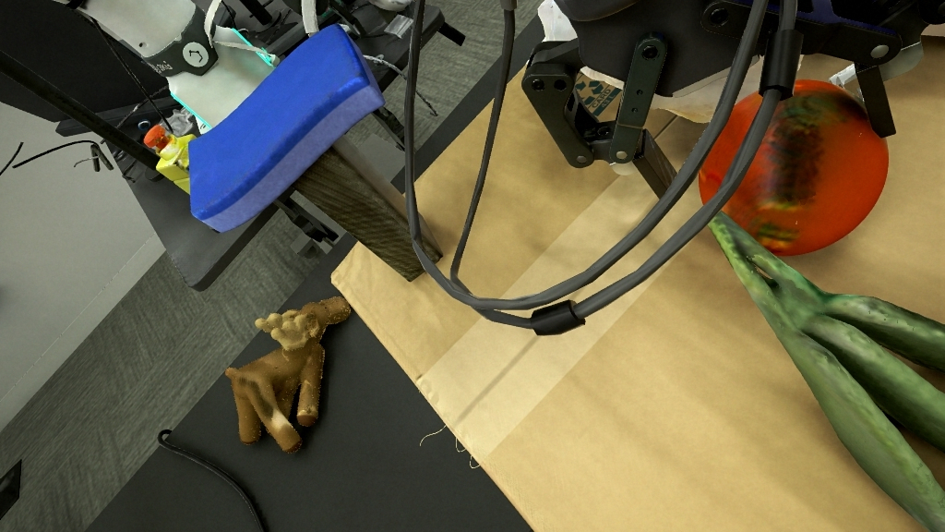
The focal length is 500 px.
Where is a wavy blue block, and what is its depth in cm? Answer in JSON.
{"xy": [300, 121], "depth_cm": 23.9}
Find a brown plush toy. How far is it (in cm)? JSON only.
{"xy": [260, 389], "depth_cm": 64.0}
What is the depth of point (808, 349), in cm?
18.3
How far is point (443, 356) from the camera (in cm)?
31.3
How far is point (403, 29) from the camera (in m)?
0.824
